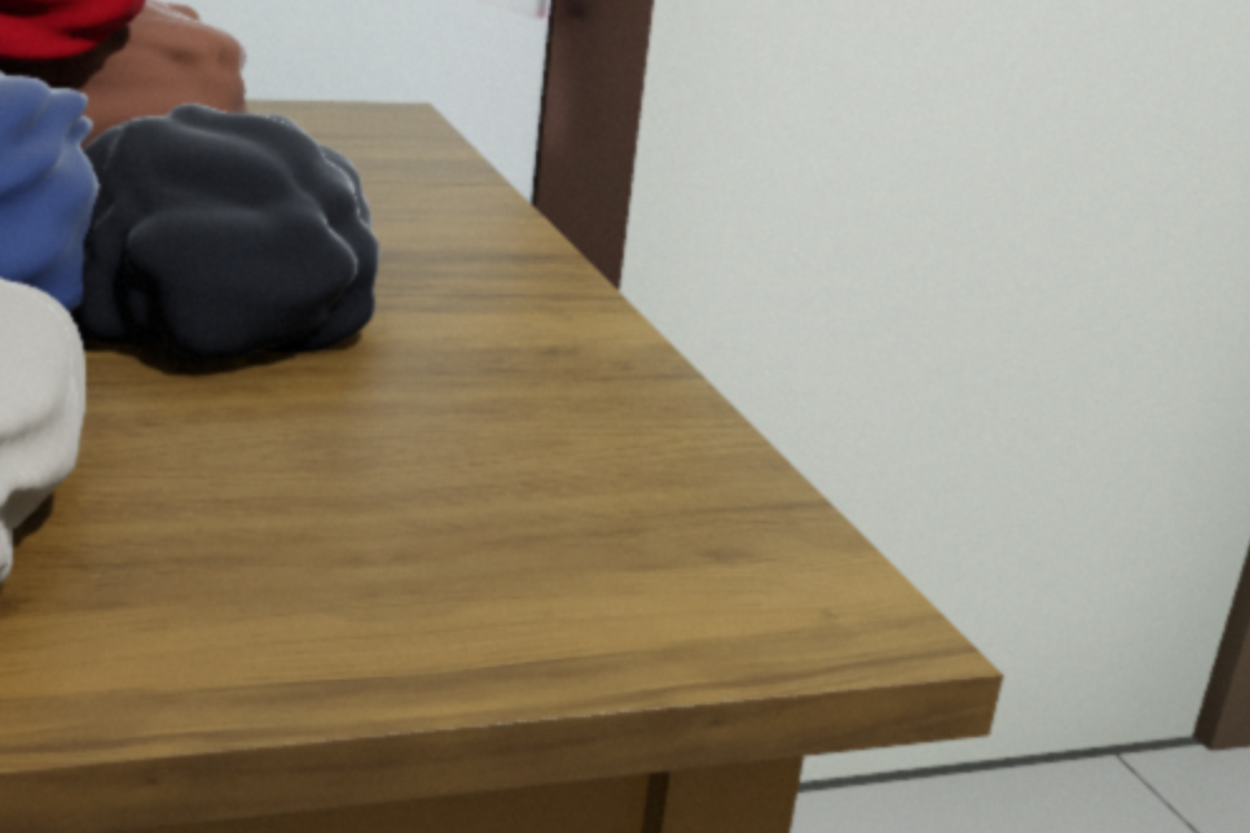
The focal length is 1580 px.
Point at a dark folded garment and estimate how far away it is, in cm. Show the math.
Location: (187, 278)
Edges: (88, 229), (377, 238)
Span in pixels = √((377 − 88)² + (238 − 229)²) = 289 px
Real span ≈ 13.5 cm
Depth = focal length × real span ÷ span in pixels = 1580 × 13.5 ÷ 289 = 73.8 cm
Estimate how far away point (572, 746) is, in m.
0.487
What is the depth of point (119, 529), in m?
0.565
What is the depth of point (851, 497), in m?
1.583
